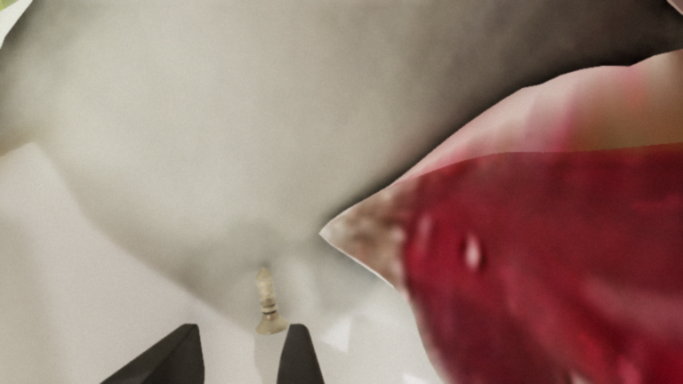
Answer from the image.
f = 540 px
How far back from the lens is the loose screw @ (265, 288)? 124 mm.
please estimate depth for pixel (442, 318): 110 mm.
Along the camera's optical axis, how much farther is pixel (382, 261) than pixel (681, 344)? 54 mm.
